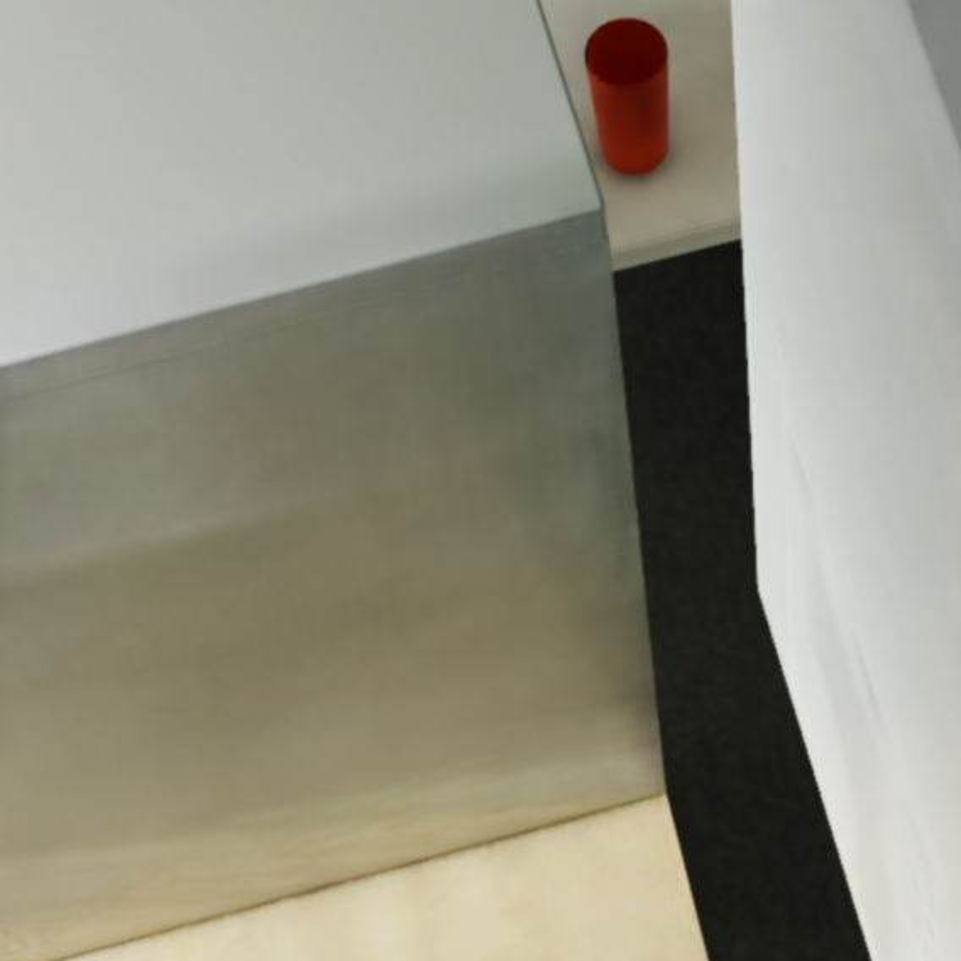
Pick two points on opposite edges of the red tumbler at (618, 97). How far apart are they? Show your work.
True size ~ 5.2 cm
Endpoints: (592, 97), (667, 97)
Size in pixels = 667 - 592 = 75 px
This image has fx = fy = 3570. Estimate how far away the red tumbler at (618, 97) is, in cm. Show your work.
Distance = focal length * true size / size in pixels = 3570 * 5.2 / 75 = 247.5 cm
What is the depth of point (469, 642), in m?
1.83
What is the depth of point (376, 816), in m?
2.00
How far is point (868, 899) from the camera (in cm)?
151.0
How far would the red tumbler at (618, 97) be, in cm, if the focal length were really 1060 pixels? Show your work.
Distance = focal length * true size / size in pixels = 1060 * 5.2 / 75 = 73.5 cm
